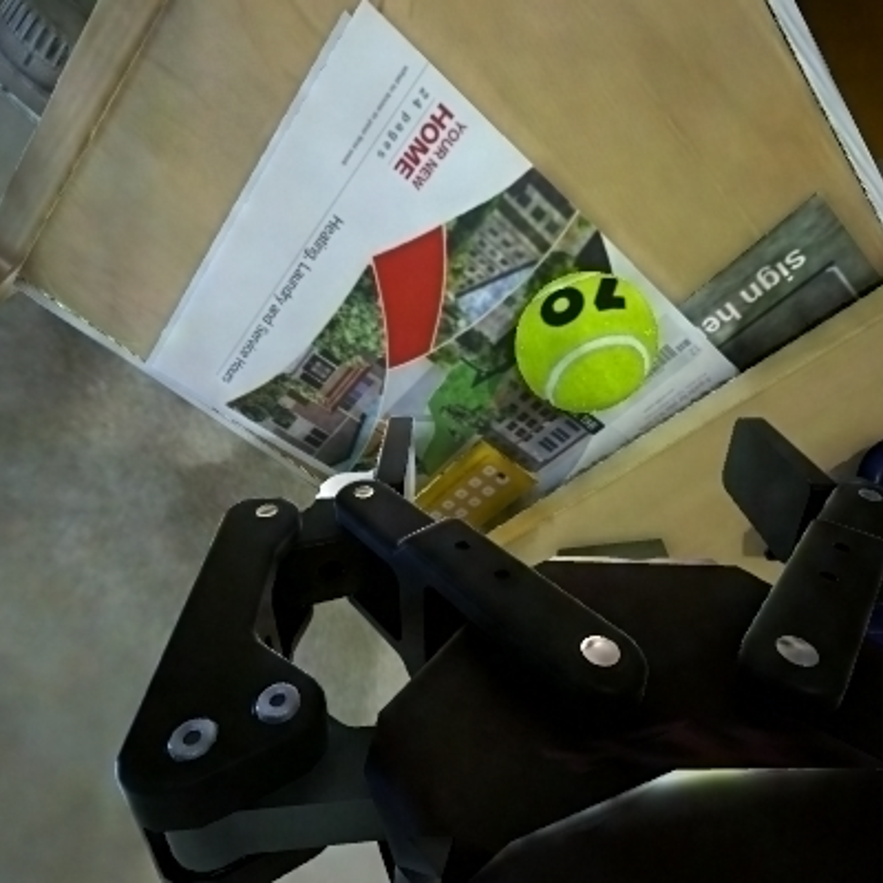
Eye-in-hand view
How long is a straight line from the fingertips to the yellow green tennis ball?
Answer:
9.3 centimetres
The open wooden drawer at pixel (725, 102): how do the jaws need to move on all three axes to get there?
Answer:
right: 8.2 centimetres, up: 9.1 centimetres, forward: 13.1 centimetres
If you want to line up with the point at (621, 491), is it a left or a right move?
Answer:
right
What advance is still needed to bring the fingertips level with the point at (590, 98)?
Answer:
13.2 centimetres
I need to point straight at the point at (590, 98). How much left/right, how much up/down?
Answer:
right: 2.4 centimetres, up: 9.3 centimetres
